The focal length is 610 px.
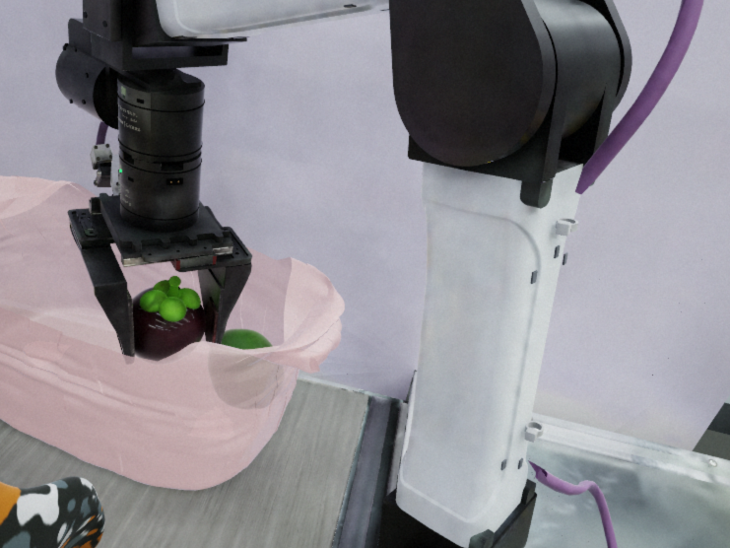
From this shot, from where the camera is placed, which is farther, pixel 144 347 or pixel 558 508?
pixel 558 508

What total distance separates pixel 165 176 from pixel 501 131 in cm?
27.9

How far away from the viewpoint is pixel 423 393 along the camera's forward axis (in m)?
0.313

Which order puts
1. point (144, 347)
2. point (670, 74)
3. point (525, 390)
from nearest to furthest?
point (670, 74), point (525, 390), point (144, 347)

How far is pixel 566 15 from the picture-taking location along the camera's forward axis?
23.1 cm

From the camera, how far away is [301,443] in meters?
0.562

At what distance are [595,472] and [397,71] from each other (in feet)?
1.618

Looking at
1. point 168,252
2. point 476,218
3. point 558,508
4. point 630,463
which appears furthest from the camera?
point 630,463

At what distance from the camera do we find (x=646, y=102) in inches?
8.84

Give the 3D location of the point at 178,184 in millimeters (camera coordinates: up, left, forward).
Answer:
(63, 132, 433)

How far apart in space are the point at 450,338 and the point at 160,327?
267 millimetres

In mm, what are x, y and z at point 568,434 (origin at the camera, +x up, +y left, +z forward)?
(-166, -212, 636)

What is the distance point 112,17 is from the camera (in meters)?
0.356

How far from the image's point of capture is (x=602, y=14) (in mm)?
262

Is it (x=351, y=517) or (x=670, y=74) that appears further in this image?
(x=351, y=517)

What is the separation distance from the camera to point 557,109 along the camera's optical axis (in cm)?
22.2

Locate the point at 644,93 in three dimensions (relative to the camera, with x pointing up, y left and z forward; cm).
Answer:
(6.6, -10.2, 22.5)

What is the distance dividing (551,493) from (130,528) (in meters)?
0.362

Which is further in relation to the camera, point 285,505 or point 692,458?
point 692,458

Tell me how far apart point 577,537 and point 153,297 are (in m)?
0.406

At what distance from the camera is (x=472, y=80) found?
0.725ft

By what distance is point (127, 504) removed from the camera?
475 millimetres

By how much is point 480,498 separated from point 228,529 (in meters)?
0.249
